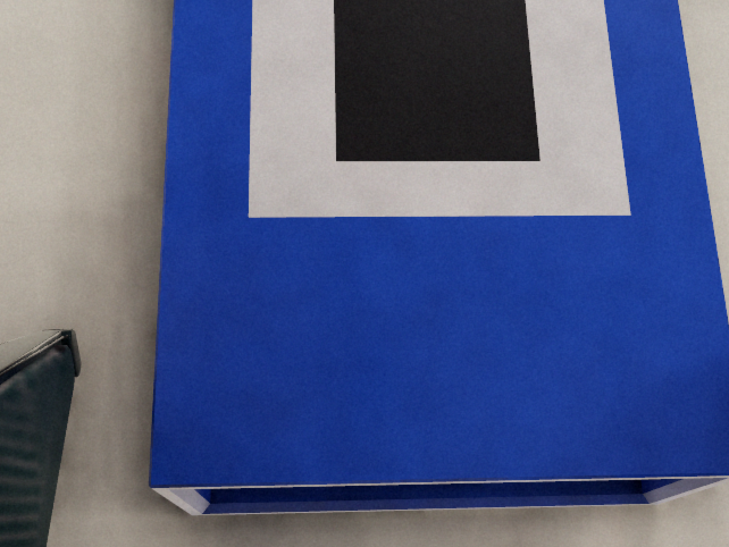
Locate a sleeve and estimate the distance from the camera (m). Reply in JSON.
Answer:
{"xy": [374, 225], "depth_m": 0.105}

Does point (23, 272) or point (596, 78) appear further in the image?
point (23, 272)

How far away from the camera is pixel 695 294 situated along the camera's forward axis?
0.338 ft

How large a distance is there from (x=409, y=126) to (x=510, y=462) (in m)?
0.041

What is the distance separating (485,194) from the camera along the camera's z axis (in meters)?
0.106

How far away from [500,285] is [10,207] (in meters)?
0.076

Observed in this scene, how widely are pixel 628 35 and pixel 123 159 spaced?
0.075 meters

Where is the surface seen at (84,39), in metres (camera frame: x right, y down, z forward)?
(-0.044, -0.037, 0.147)

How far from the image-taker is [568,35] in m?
0.114

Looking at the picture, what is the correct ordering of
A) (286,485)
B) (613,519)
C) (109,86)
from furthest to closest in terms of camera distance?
(109,86), (613,519), (286,485)

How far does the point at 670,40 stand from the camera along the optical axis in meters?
0.115

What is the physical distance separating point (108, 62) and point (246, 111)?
0.047 m

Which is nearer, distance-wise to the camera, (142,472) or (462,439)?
(462,439)

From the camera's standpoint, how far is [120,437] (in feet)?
0.413

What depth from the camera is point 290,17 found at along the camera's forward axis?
0.373 feet

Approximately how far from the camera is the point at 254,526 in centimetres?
12.2

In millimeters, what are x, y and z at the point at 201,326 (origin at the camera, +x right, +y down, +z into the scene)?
(-18, 6, 100)

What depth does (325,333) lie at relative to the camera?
0.328ft
